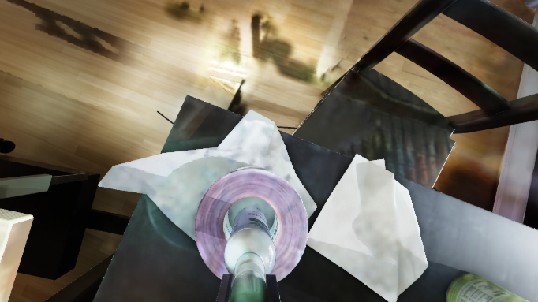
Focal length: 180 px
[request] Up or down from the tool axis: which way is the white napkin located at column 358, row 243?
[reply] Down
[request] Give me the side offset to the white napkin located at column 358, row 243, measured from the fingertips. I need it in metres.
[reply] Right 0.165 m
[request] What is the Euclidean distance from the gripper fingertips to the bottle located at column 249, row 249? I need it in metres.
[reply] ~0.035 m
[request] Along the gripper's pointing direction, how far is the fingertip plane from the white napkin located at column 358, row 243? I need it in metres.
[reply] ~0.157 m
